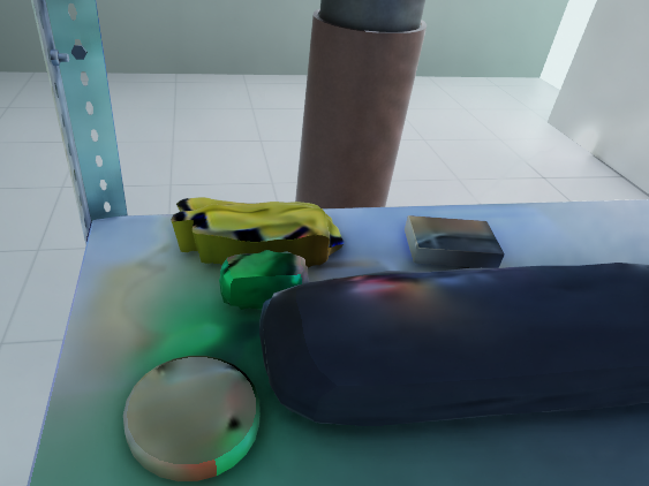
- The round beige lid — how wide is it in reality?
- about 3.3 inches
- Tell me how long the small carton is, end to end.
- about 3.4 inches
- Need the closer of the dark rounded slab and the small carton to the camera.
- the dark rounded slab
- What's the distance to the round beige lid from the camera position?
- about 12.3 inches
